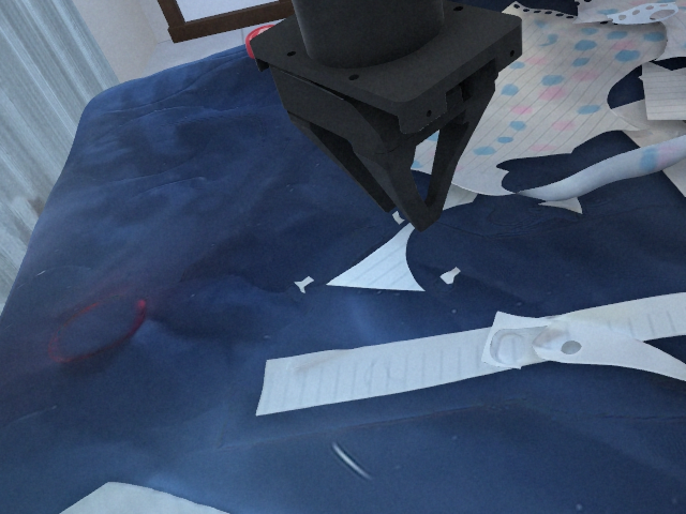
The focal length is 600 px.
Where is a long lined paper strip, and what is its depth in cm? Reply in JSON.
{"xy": [434, 365], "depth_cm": 26.0}
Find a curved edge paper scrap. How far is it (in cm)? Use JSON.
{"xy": [384, 259], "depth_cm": 31.2}
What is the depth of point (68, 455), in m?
0.276
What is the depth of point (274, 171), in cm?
39.4
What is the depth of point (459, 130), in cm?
26.8
